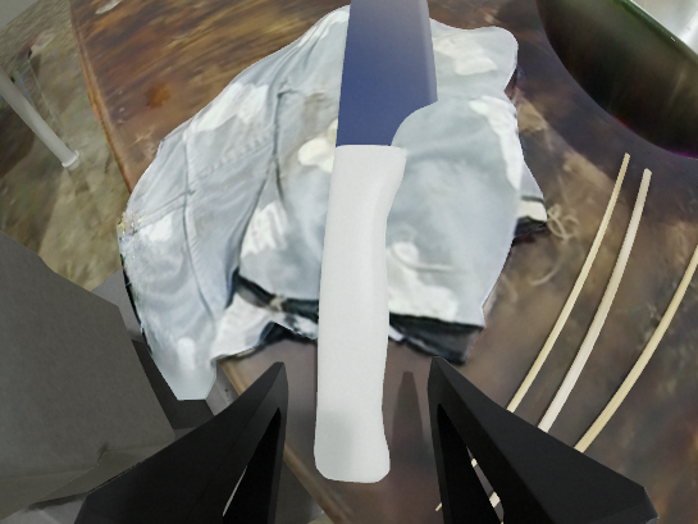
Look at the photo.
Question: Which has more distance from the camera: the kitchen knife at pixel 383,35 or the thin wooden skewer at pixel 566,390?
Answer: the kitchen knife

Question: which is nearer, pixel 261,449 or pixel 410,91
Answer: pixel 261,449

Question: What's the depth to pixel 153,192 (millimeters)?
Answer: 163 mm

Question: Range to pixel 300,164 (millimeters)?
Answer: 136 mm

